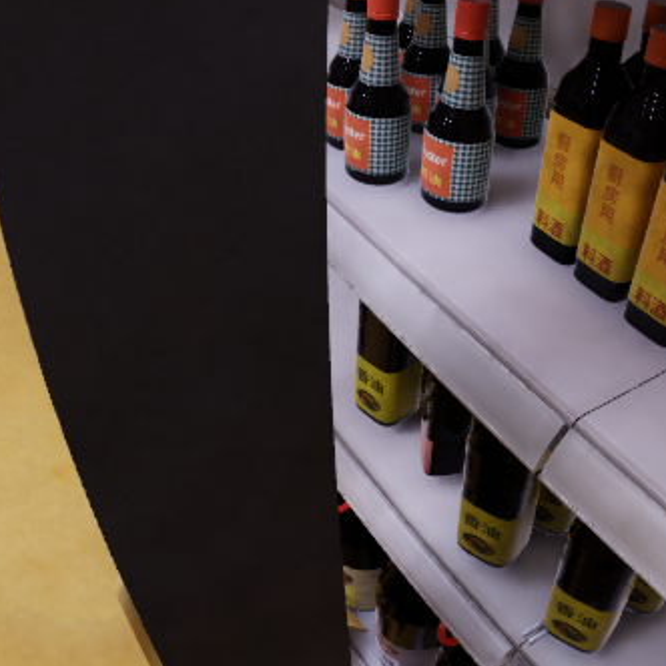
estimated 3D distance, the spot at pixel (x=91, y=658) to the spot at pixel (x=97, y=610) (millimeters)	97
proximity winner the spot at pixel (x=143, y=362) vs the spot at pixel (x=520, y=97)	spot at pixel (x=143, y=362)
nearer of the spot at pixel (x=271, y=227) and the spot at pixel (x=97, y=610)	spot at pixel (x=271, y=227)
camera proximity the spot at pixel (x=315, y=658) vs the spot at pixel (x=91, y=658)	spot at pixel (x=315, y=658)
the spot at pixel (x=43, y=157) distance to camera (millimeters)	273
